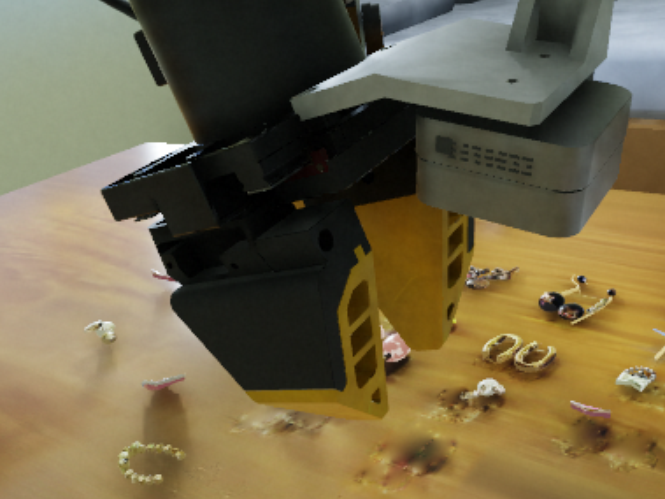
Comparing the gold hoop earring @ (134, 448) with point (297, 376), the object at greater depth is the gold hoop earring @ (134, 448).
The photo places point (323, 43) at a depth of 0.210 m.
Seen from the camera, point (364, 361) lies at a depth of 0.233 m.
